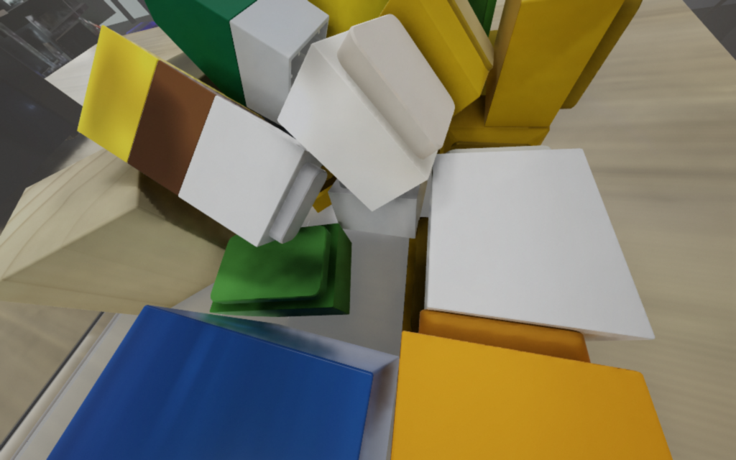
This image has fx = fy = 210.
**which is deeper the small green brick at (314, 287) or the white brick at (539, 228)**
small green brick

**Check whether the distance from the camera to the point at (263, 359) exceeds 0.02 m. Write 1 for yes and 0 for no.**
1

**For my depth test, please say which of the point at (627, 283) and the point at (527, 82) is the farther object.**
point at (527, 82)

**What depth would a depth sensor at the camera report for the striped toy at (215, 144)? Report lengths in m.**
0.060

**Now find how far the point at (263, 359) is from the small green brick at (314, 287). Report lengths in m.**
0.033

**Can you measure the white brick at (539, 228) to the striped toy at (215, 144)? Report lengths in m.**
0.082

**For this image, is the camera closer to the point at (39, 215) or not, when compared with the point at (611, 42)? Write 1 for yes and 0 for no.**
0

